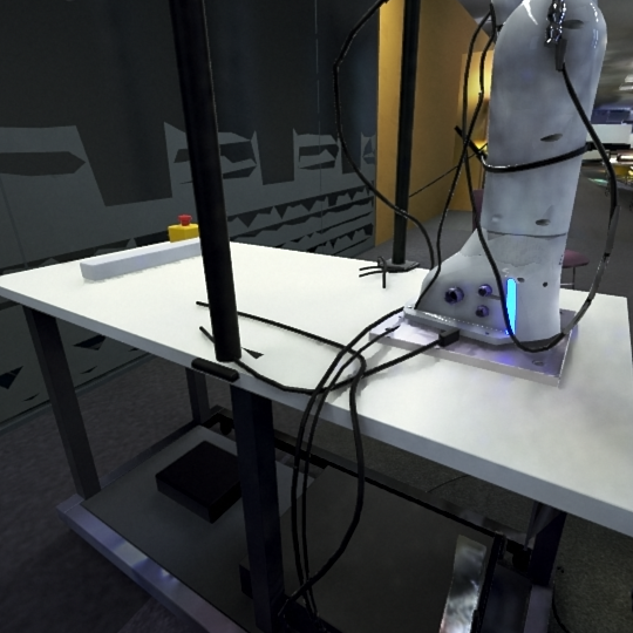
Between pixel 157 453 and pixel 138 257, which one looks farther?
pixel 157 453

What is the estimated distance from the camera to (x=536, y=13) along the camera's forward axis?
385mm

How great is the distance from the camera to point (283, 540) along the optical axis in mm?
955

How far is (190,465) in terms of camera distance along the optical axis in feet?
4.057

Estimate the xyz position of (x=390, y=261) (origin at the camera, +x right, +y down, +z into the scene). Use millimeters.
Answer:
(180, -131, 1000)

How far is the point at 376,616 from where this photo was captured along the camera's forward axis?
792 mm

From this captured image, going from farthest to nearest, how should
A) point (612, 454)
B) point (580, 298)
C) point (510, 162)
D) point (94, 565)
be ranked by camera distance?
point (94, 565) → point (580, 298) → point (510, 162) → point (612, 454)

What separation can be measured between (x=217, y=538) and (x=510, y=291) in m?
0.956

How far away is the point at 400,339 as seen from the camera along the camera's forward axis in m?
0.579

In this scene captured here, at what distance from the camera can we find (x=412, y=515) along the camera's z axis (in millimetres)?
1009

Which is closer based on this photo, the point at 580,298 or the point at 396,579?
the point at 580,298

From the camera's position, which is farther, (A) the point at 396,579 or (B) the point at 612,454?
(A) the point at 396,579

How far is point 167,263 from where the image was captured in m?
1.049

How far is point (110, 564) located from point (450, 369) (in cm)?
110.7

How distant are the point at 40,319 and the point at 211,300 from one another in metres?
0.716

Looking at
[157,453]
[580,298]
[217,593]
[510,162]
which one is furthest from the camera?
[157,453]

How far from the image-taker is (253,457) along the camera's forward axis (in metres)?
0.681

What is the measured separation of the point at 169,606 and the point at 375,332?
0.822 m

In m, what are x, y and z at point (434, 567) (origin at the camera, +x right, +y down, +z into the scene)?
(0.251, 0.536, 0.878)

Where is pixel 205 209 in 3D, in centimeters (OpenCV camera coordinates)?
(-12.6, -12.2, 48.1)

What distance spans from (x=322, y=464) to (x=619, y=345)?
3.205 feet

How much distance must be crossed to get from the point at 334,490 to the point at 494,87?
0.965 meters

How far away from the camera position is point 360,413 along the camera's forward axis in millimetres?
440
